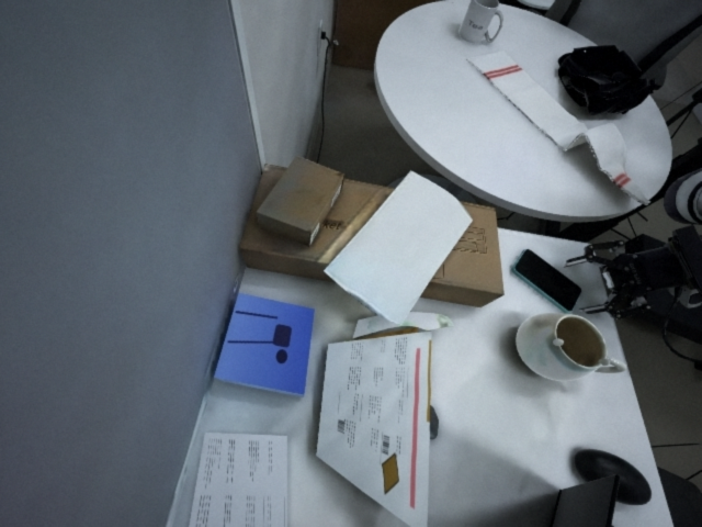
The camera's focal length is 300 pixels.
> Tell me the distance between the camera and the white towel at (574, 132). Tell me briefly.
Looks like 32.9 inches.
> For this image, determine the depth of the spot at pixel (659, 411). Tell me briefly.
Somewhere near 52.0 inches.
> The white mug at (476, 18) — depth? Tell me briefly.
Estimated at 35.5 inches.
